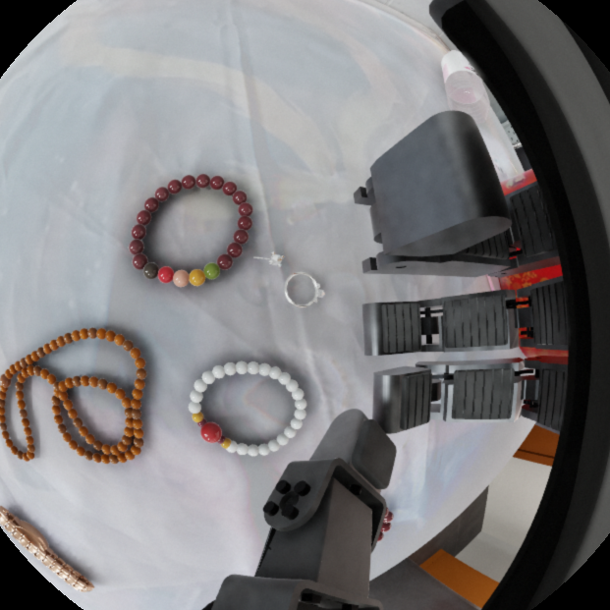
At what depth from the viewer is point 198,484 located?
113mm

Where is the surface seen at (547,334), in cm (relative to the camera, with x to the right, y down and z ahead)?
(8.3, 1.0, 6.2)

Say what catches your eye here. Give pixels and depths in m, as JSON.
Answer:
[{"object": "white bead bracelet", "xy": [210, 428], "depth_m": 0.113}, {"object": "brown bead necklace", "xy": [130, 431], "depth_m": 0.100}, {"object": "dark red bead bracelet", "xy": [135, 247], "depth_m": 0.108}]

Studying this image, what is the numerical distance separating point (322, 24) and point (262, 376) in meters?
0.395

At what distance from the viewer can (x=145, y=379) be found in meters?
0.111

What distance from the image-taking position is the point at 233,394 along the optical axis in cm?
12.7

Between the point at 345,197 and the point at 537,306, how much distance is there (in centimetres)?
13.4

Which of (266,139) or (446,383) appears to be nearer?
(446,383)

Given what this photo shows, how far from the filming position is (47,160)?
0.298 feet

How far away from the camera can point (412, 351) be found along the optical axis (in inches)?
4.22

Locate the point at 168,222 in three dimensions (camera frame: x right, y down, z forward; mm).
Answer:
(-73, -44, 123)

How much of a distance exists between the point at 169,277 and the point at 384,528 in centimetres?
22.7

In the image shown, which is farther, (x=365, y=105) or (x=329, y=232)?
(x=365, y=105)

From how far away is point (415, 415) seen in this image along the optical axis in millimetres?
87

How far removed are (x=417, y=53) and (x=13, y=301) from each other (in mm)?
579

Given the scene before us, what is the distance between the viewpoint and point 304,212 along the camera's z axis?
0.501ft

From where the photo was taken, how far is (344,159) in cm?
16.9

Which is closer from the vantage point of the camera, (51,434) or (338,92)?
(51,434)
